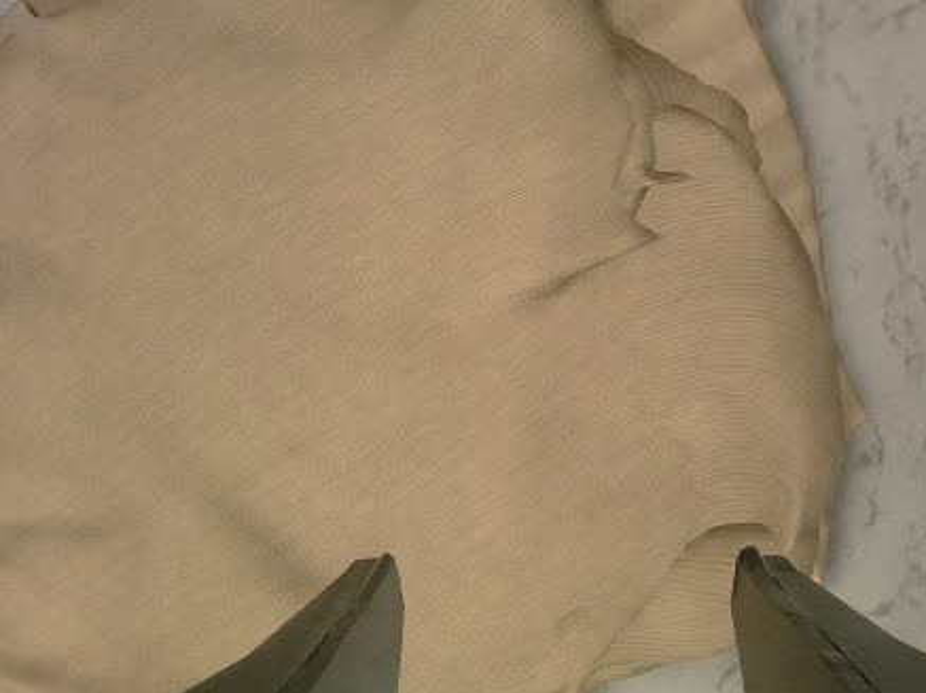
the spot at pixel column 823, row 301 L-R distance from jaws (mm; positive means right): 58
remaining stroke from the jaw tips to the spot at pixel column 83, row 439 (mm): 120
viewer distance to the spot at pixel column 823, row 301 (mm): 245
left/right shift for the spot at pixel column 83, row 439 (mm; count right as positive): -127
